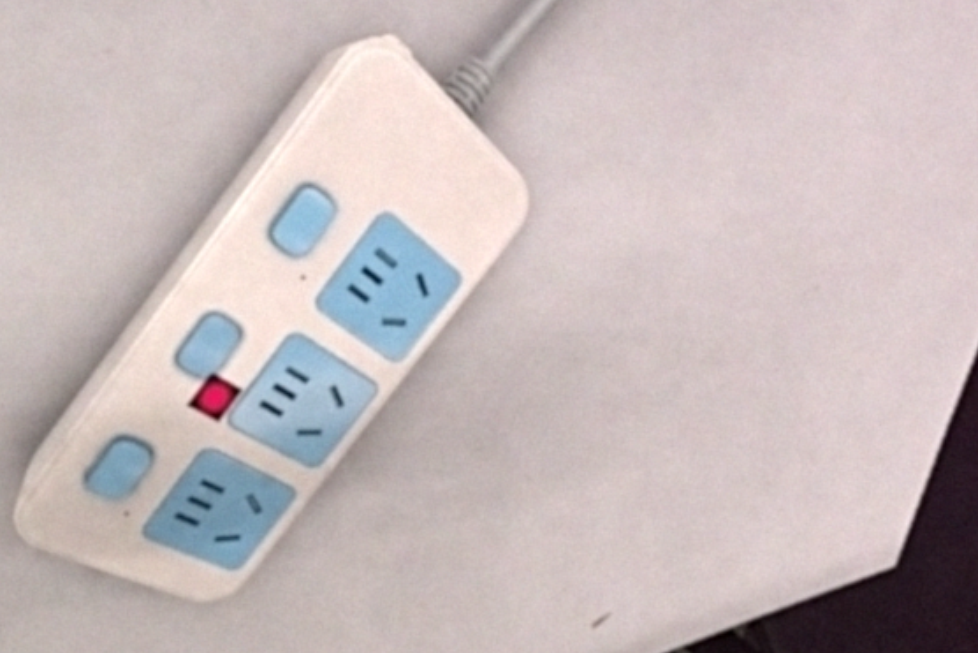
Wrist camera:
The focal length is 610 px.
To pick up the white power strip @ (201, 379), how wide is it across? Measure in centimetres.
7.2 centimetres
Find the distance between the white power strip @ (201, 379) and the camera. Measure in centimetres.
16.9 centimetres
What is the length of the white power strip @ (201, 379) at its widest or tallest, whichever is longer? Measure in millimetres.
184 millimetres
